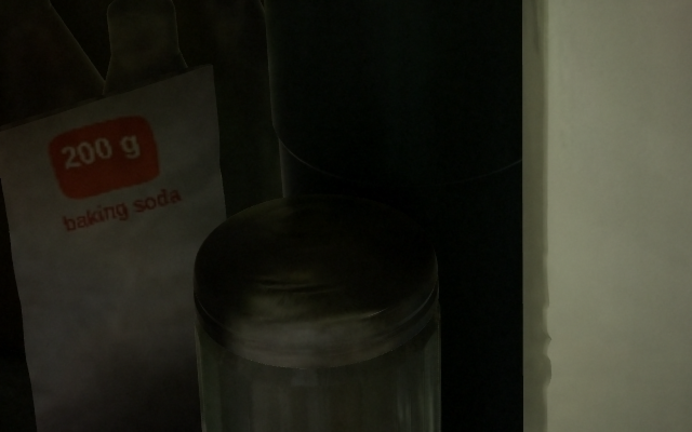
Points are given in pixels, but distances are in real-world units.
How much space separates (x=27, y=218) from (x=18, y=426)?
103 millimetres

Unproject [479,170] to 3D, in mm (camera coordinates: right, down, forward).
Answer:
(38, -13, 647)

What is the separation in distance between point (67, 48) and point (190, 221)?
0.322 ft

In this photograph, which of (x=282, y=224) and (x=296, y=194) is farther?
(x=296, y=194)

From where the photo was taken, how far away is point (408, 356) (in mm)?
607

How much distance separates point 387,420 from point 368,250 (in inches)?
1.84

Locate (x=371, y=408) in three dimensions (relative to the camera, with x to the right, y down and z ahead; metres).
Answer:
(0.007, 0.052, 0.606)

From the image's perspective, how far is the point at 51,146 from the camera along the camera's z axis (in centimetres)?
69.6

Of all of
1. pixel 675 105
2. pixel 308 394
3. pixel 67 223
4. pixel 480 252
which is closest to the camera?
pixel 675 105

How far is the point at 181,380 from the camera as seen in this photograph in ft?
2.450

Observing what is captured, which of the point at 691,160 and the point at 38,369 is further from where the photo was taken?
the point at 38,369

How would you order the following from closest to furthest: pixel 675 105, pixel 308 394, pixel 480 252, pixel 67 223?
1. pixel 675 105
2. pixel 308 394
3. pixel 480 252
4. pixel 67 223

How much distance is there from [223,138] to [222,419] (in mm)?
184

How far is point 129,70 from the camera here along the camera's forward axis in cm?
72.6

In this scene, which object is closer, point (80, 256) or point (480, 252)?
point (480, 252)

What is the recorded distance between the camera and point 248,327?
59.5cm

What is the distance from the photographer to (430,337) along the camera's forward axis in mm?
615

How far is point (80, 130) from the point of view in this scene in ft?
2.276

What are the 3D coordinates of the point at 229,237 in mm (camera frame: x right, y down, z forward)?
(-32, 6, 622)

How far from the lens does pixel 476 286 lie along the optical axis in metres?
0.670

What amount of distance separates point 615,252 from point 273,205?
158mm

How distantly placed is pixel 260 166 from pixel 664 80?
13.04 inches

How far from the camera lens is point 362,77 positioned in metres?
0.630
